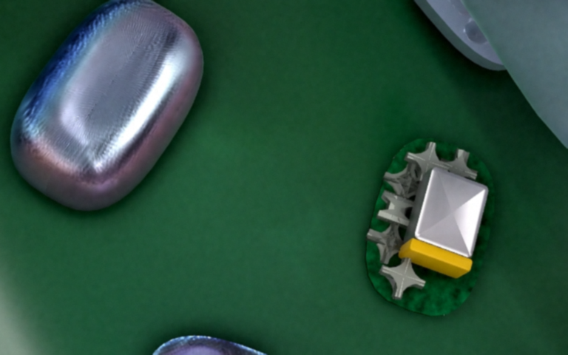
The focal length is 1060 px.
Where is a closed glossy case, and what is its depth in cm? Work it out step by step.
Pixel: (109, 84)
Endpoints: (44, 194), (171, 12)
Apparent span = sqrt((171 - 44)^2 + (194 - 12)^2) = 222 px
Physical span: about 6.2 cm
Distance from the camera = focal length * physical span / apparent span = 1060 * 6.2 / 222 = 29.6 cm
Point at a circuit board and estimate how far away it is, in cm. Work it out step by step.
Pixel: (434, 265)
Endpoints: (406, 309), (454, 144)
Apparent span = sqrt((454 - 406)^2 + (309 - 144)^2) = 172 px
Physical span: about 5.4 cm
Distance from the camera = focal length * physical span / apparent span = 1060 * 5.4 / 172 = 33.3 cm
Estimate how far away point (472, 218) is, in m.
0.306
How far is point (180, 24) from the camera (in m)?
0.300
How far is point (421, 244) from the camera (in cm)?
30.1
